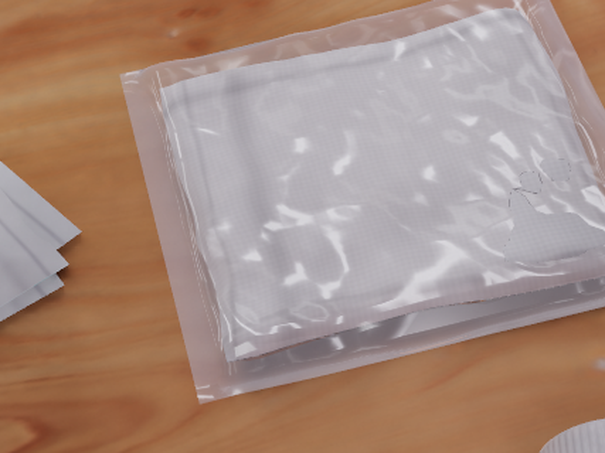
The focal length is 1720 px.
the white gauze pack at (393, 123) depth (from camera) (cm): 36.5
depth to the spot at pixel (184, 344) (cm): 34.9
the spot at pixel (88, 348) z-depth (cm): 35.0
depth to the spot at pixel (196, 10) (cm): 41.3
